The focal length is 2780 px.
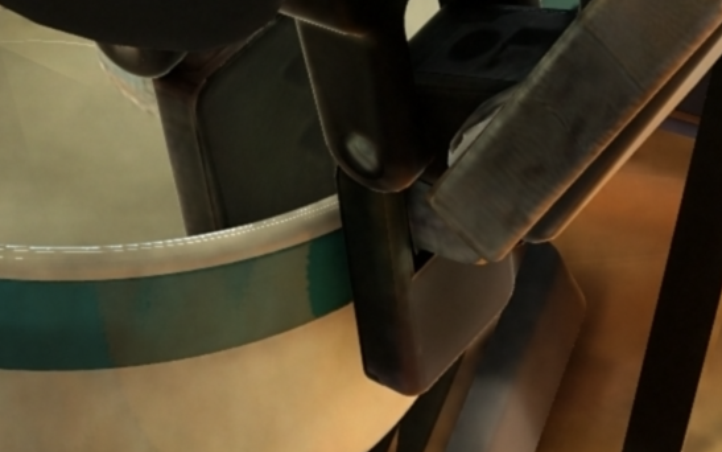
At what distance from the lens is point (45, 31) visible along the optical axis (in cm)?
42.3

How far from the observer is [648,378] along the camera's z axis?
0.416 m

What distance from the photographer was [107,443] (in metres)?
0.329

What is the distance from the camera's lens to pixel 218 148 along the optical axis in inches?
12.73

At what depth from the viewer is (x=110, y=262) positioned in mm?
306

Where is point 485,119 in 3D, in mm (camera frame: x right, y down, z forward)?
(12, -11, 277)

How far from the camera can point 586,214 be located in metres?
0.468

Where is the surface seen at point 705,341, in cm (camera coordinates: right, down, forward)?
(5.1, 1.7, 40.9)

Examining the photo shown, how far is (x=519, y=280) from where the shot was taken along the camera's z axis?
43.3 centimetres

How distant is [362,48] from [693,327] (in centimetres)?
13.9

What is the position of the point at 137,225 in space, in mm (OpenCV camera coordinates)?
(-32, 0, 394)

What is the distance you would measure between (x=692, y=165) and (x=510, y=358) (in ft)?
0.154

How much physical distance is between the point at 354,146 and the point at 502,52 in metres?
0.019

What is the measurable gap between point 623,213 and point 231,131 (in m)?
0.157

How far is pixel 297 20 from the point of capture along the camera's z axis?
286 mm

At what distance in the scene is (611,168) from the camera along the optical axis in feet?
0.884
